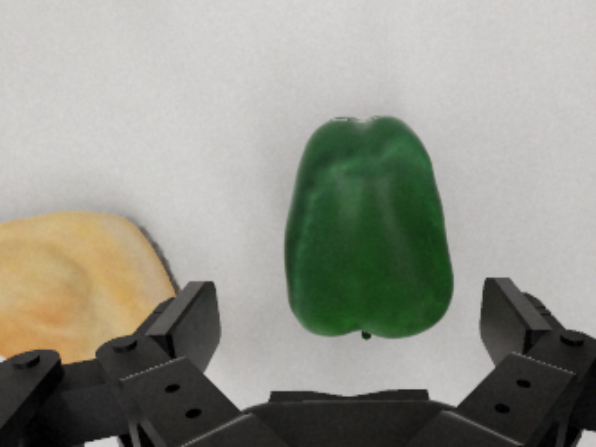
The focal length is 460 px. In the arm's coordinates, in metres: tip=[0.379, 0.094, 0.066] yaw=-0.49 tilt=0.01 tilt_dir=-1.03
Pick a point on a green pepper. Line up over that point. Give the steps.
Green pepper: pixel (353, 175)
Where the gripper would land: (349, 268)
Offset right in the picture ≈ 0.002 m
Offset up in the picture ≈ 0.036 m
Picture right, in the arm's axes = (cos(yaw), sin(yaw)) = (cos(-0.49), sin(-0.49)) = (0.882, -0.471)
Picture up, in the arm's axes = (-sin(yaw), cos(yaw)) = (0.471, 0.882)
Move = offset right × picture right + offset up × picture up = 0.002 × (0.882, -0.471) + 0.036 × (0.471, 0.882) = (0.019, 0.031) m
Target = tip + move = (0.379, 0.094) + (0.019, 0.031) = (0.398, 0.125) m
Distance to move = √(0.019² + 0.031²) = 0.036 m
Already lined up (within 0.02 m)? 0.036 ≥ 0.02, so no
